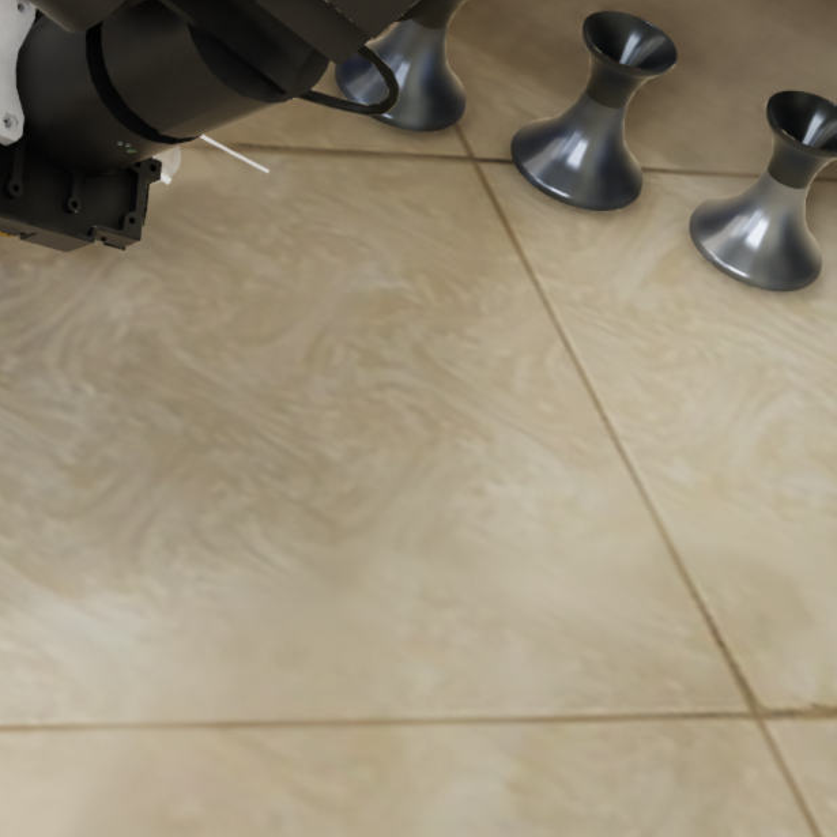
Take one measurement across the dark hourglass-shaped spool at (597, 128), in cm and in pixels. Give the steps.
Physical size ≈ 7.6 cm
Endpoints: (555, 199), (659, 28)
Size in pixels = √((659 − 555)² + (199 − 28)²) = 200 px
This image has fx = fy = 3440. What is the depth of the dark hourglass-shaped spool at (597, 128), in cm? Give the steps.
Distance from the camera = focal length × physical size ÷ size in pixels = 3440 × 7.6 ÷ 200 = 130.7 cm
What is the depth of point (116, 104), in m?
1.09
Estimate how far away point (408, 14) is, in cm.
102.9
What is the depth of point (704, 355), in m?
1.26
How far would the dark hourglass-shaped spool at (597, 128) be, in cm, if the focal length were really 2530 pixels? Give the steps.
Distance from the camera = focal length × physical size ÷ size in pixels = 2530 × 7.6 ÷ 200 = 96.1 cm
